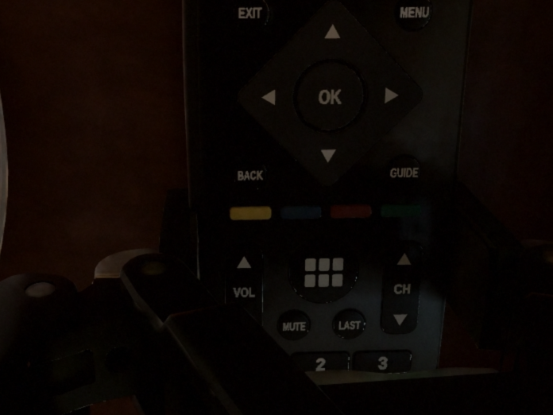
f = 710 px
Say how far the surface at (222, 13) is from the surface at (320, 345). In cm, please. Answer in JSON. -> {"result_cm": 7.3}
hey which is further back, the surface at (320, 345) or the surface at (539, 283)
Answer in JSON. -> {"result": "surface at (320, 345)"}
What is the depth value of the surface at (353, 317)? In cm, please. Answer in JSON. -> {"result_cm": 15.5}
